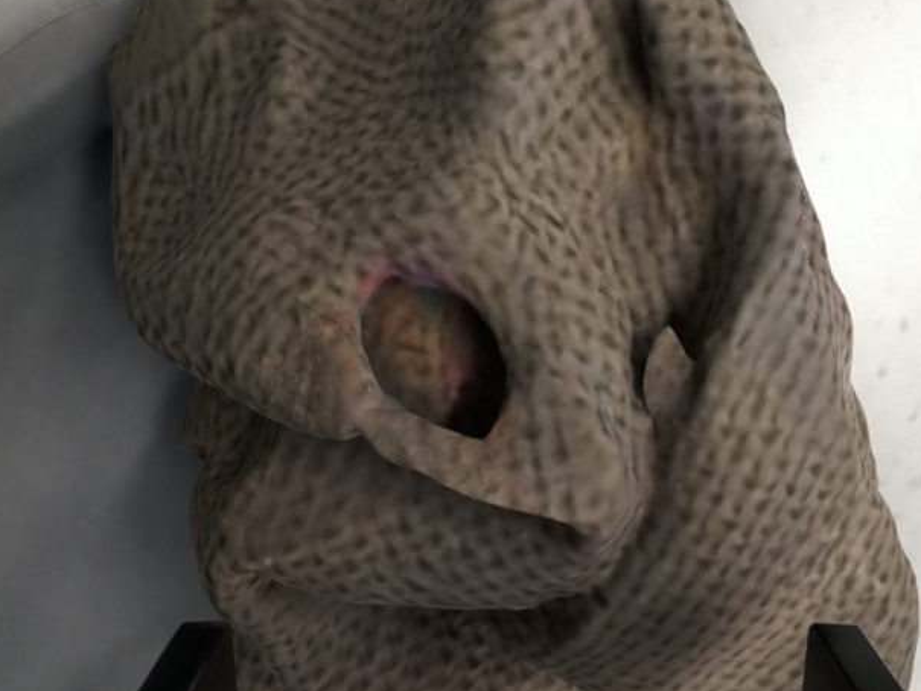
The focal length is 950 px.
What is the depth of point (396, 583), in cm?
16.9
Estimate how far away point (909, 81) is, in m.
0.211
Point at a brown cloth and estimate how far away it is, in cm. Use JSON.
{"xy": [529, 499], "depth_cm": 14.6}
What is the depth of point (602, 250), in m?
0.160
